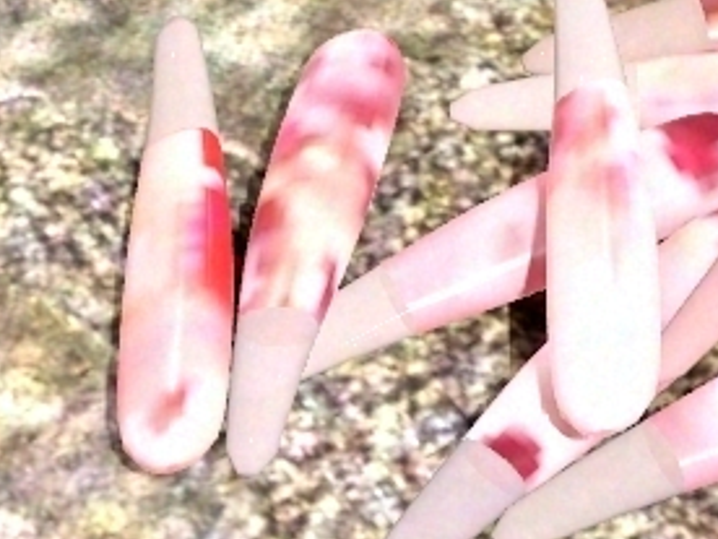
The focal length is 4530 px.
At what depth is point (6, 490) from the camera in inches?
28.91

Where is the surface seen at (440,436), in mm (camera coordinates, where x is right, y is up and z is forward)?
(13, -27, 740)

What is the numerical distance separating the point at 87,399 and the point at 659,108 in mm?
110

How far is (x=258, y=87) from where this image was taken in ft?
2.580

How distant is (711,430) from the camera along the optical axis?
0.725 metres

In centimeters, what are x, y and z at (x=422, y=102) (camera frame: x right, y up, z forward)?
(1.1, 2.9, 78.4)

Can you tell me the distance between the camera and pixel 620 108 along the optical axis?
2.448 feet

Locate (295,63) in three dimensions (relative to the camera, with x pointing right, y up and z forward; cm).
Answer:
(-1.1, 3.6, 79.0)

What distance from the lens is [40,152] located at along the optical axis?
0.778 m

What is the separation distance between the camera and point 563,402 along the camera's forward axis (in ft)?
2.348

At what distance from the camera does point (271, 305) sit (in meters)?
0.736

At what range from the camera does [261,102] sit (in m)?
0.784

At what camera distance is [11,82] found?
788 mm
